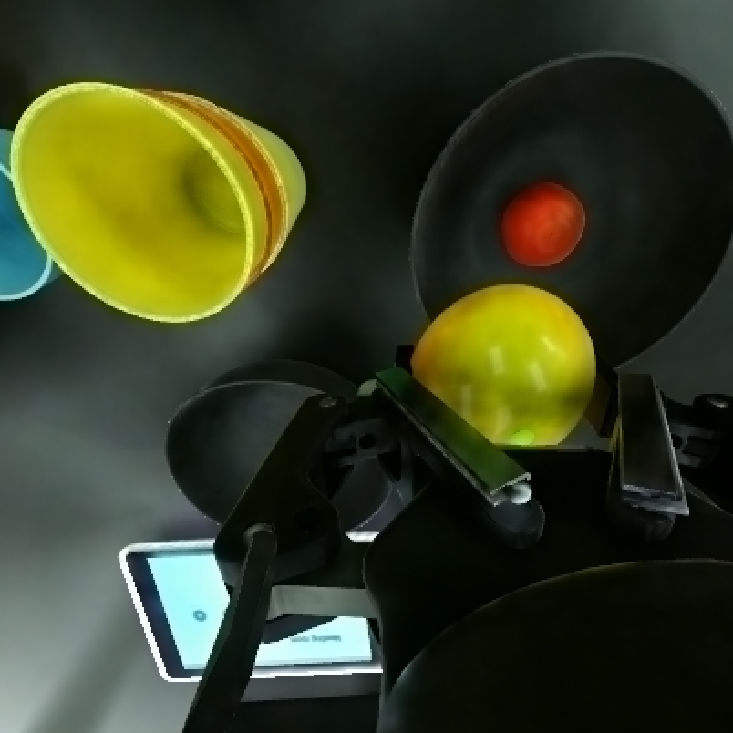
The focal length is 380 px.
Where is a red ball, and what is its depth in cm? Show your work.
Pixel: (538, 208)
Edge pixels: (514, 197), (569, 253)
Apparent size = sqrt((569 - 514)^2 + (253 - 197)^2) = 78 px
Actual size: about 4.6 cm
Distance = focal length * actual size / apparent size = 380 * 4.6 / 78 = 22.4 cm
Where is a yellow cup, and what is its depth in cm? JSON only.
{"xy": [88, 154], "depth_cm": 14.4}
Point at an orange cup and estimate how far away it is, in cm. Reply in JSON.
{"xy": [219, 123], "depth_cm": 13.6}
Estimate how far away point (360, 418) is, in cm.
11.6
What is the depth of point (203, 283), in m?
0.173
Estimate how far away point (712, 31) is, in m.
0.206
